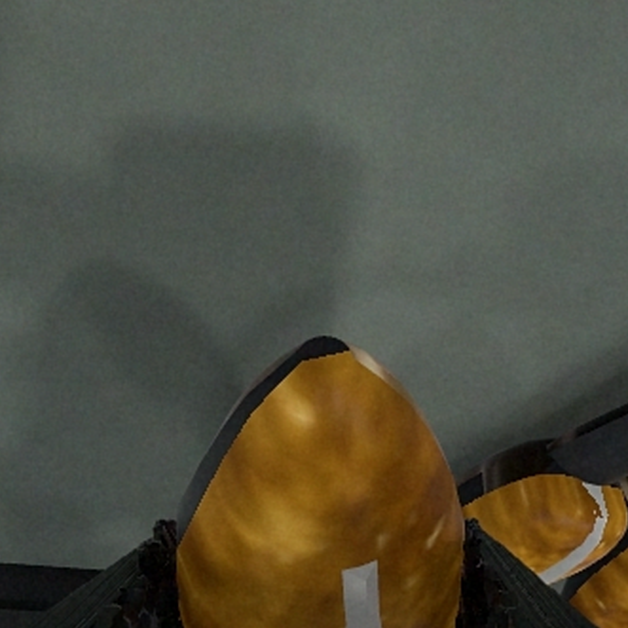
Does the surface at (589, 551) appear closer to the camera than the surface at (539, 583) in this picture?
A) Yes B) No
B
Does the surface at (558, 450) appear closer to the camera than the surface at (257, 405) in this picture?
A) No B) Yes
A
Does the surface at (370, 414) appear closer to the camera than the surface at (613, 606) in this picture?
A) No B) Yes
B
